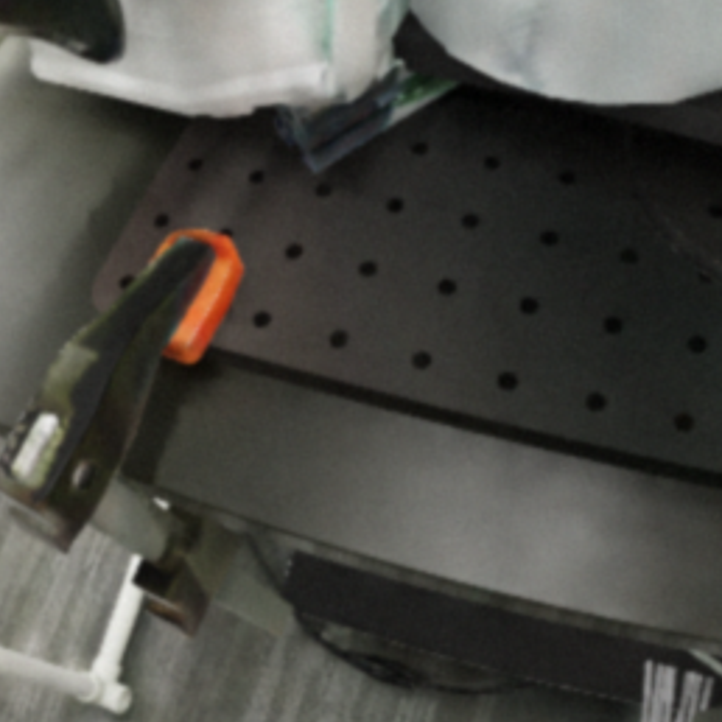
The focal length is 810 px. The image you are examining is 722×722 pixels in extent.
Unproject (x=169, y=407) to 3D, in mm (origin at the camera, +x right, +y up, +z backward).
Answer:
(-60, -15, -252)

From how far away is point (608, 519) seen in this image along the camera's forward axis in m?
0.215

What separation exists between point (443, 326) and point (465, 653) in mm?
785

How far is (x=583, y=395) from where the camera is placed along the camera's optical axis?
0.219 meters

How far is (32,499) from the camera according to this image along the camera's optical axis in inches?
7.61

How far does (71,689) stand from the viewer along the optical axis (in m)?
0.975

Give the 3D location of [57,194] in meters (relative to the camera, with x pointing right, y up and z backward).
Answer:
(-0.121, 0.062, -0.302)

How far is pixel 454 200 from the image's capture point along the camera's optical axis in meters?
0.256

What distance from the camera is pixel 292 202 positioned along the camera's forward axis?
26.5 cm

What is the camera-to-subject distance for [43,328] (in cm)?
27.3

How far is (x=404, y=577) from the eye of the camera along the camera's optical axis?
23.0cm

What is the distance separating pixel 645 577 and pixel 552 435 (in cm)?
4.7

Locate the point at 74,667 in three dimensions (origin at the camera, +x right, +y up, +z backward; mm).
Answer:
(-433, -446, -1100)

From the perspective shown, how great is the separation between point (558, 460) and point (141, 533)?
0.441ft

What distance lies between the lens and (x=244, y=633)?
1094 mm
